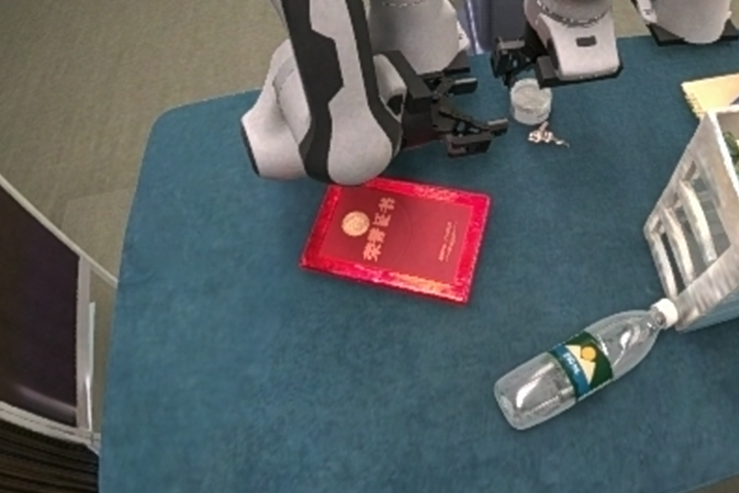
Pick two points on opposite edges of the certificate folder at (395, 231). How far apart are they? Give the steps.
Real span ≈ 21.5 cm
Edges: (319, 214), (477, 251)
Span in pixels = √((477 - 319)² + (251 - 214)²) = 162 px
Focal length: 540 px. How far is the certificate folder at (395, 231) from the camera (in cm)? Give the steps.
Distance from the camera = focal length × real span / span in pixels = 540 × 21.5 / 162 = 71.7 cm
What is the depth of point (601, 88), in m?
0.81
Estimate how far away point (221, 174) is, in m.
0.79
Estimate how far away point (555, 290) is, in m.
0.63
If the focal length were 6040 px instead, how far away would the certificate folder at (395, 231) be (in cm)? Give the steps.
Distance from the camera = focal length × real span / span in pixels = 6040 × 21.5 / 162 = 801.6 cm
